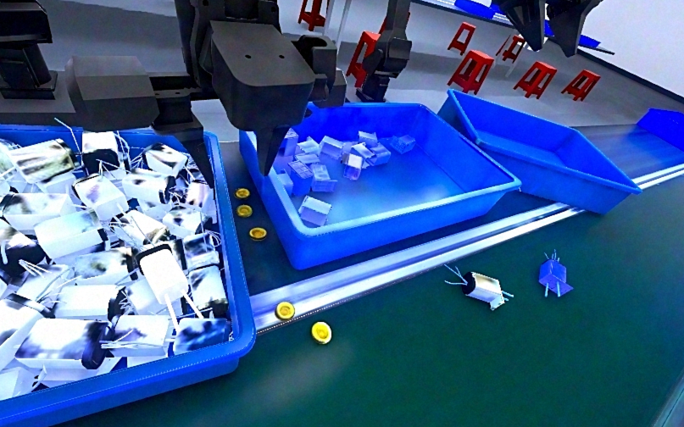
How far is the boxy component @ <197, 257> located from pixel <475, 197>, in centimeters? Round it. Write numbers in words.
thirty-eight centimetres
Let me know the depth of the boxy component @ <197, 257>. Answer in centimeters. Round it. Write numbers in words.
twenty-eight centimetres
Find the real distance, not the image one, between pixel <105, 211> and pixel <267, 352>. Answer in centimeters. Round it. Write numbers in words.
twenty-one centimetres
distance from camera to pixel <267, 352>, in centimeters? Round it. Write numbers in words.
twenty-nine centimetres
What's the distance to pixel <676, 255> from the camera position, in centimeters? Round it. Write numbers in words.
sixty-eight centimetres
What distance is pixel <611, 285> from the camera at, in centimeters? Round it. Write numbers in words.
fifty-three centimetres
